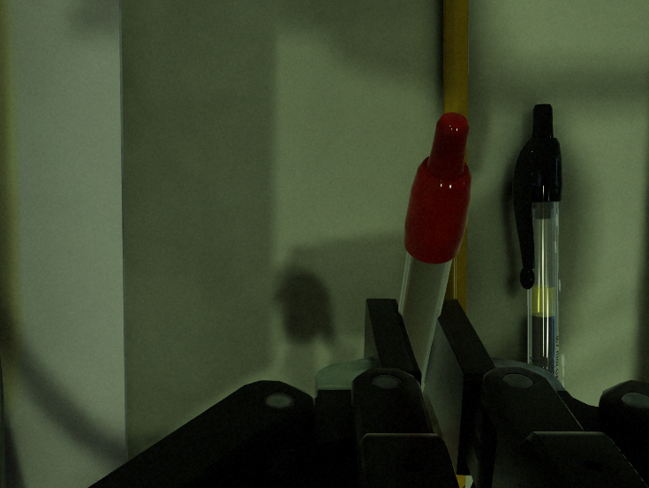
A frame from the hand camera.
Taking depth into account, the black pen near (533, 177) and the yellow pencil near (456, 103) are 33 millimeters apart.
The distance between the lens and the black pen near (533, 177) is 219 millimeters.
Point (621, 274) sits 243 millimeters from the camera.
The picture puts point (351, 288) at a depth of 216 millimeters.
